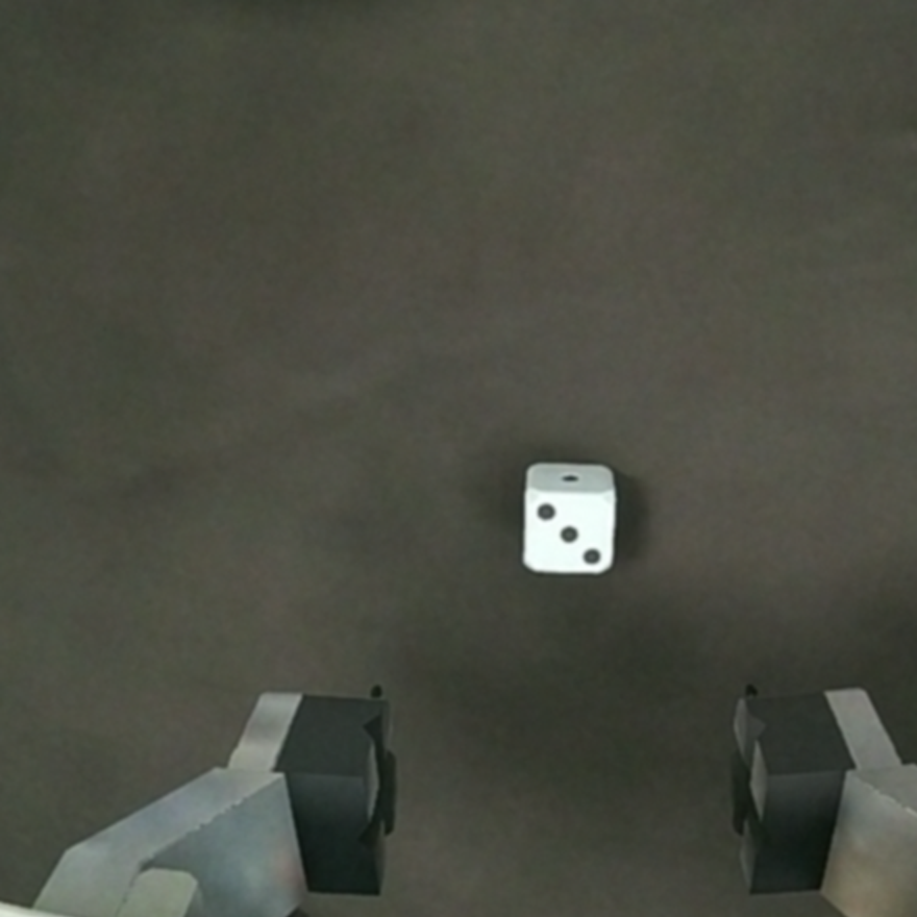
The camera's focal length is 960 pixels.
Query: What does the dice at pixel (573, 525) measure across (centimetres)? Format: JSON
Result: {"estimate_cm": 1.6}
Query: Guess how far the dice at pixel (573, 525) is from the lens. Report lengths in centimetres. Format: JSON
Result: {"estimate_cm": 16.6}
